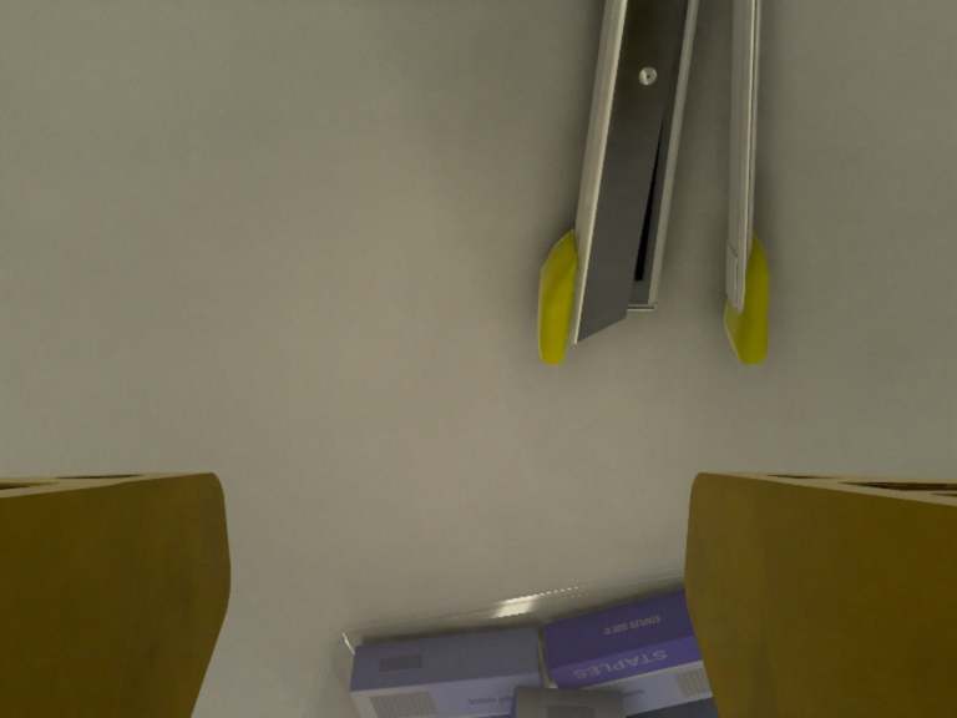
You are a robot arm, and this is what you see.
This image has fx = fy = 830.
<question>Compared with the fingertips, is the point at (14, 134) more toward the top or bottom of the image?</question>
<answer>top</answer>
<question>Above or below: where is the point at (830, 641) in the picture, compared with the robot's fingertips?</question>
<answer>below</answer>
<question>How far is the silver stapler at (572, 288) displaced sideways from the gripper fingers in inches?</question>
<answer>right 0.7 inches</answer>
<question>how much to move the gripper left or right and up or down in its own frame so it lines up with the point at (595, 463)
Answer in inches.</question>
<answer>right 1.1 inches and down 1.4 inches</answer>
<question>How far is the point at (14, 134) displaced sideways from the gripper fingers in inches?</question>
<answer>left 3.1 inches</answer>
